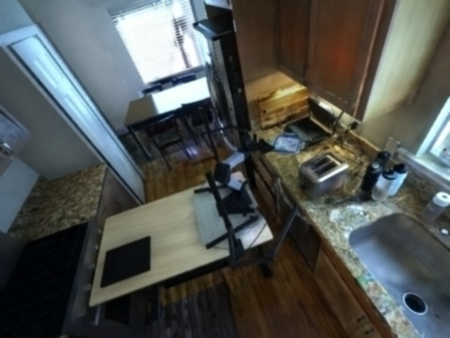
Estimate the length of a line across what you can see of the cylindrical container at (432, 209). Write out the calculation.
True size ≈ 17.9 cm
Edges: (424, 219), (447, 193)
Size in pixels = √((447 − 424)² + (219 − 193)²) = 35 px
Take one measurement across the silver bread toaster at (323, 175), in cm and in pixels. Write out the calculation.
True size ≈ 25.1 cm
Edges: (314, 156), (331, 191)
Size in pixels = √((331 − 314)² + (191 − 156)²) = 39 px
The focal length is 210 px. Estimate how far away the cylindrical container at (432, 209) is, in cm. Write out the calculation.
Distance = focal length × true size ÷ size in pixels = 210 × 17.9 ÷ 35 = 107.4 cm
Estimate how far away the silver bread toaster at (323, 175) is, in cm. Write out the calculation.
Distance = focal length × true size ÷ size in pixels = 210 × 25.1 ÷ 39 = 135.2 cm
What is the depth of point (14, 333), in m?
1.125
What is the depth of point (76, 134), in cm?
195.9
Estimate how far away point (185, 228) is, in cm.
150.0
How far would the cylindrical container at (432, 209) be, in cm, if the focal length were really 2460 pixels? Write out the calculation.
Distance = focal length × true size ÷ size in pixels = 2460 × 17.9 ÷ 35 = 1258.1 cm
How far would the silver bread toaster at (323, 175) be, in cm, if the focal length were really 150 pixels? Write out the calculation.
Distance = focal length × true size ÷ size in pixels = 150 × 25.1 ÷ 39 = 96.5 cm
